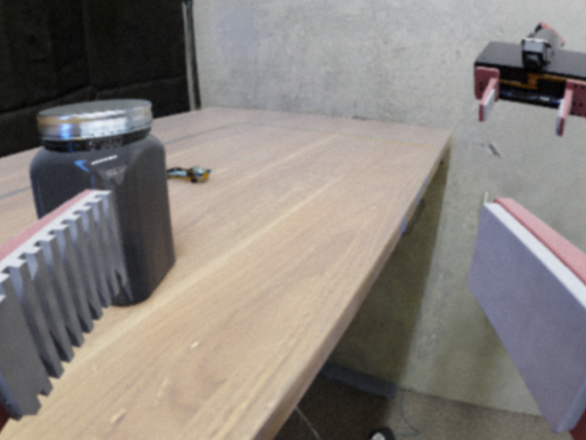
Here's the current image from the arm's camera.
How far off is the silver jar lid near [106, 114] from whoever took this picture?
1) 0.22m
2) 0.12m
1

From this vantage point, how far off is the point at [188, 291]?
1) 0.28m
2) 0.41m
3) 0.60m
1

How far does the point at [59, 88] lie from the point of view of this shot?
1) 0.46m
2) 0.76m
2

